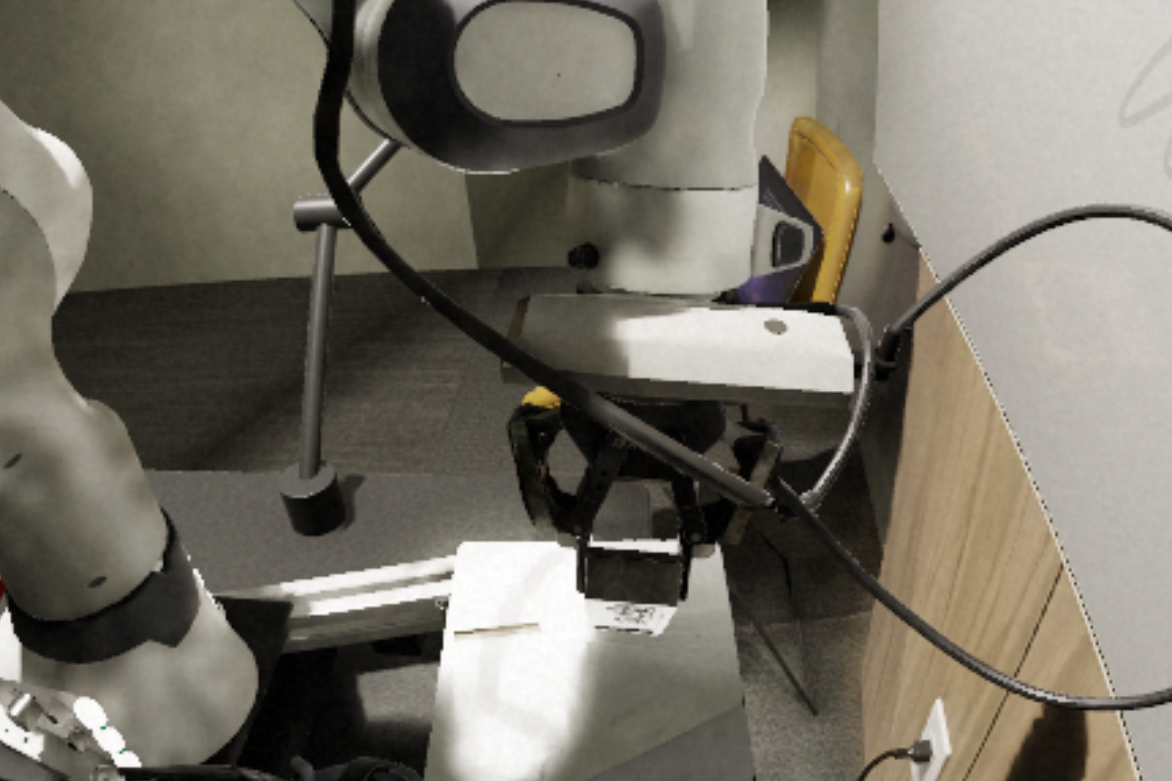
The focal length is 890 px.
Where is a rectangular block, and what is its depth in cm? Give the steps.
Location: (632, 578)
Edges: (584, 587), (679, 595)
Span in pixels = √((679 − 584)² + (595 − 587)²) = 95 px
True span ≈ 5.0 cm
Distance from the camera = focal length × true span ÷ span in pixels = 890 × 5.0 ÷ 95 = 46.8 cm
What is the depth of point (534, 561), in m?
0.654
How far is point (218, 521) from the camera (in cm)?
84.2
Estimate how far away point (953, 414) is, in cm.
98.4
